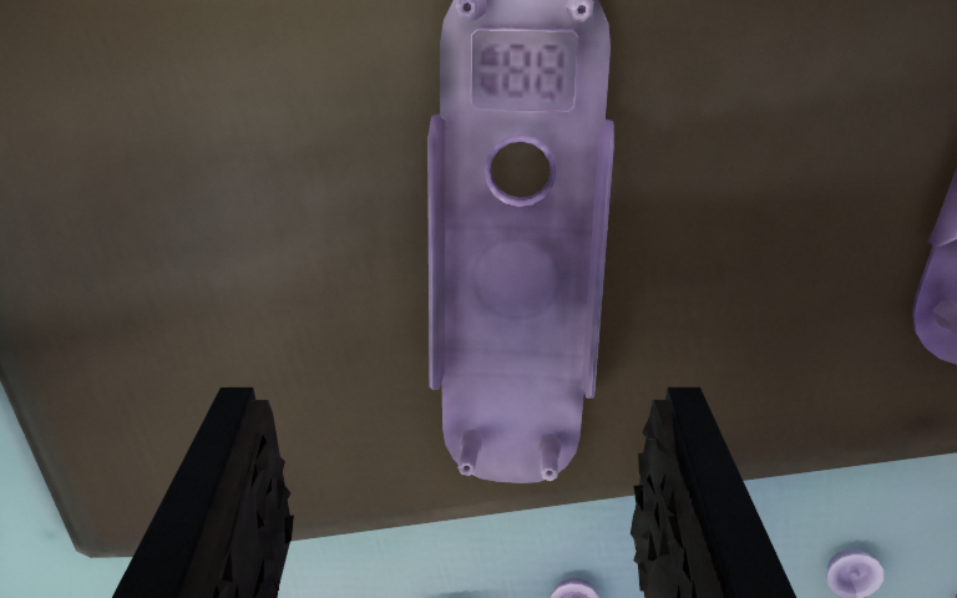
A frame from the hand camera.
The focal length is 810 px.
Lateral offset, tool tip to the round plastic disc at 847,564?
right by 0.082 m
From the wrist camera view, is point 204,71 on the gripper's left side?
yes
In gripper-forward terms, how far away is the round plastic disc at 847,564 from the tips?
0.037 m
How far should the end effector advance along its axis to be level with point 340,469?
0.046 m
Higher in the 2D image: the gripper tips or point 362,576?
the gripper tips
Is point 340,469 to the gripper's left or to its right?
left
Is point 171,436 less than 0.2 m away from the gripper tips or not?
yes
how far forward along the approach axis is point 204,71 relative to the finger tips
0.064 m
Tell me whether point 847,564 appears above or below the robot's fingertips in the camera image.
below
